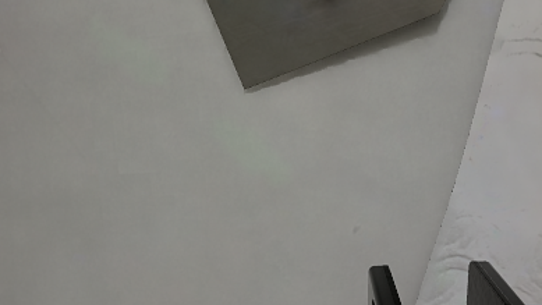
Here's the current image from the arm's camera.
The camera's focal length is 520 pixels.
In the real scene, the point at (475, 233) and the point at (524, 139) are separated by 1.9 inches, point to point.
The distance from the camera to the point at (475, 233) is 9.2 inches.
By my estimate, the point at (330, 38) is 9.2 inches from the camera.
The point at (479, 222) and the point at (244, 49) are 5.3 inches apart.
In this image, the depth of the point at (514, 0) is roughly 8.7 inches.
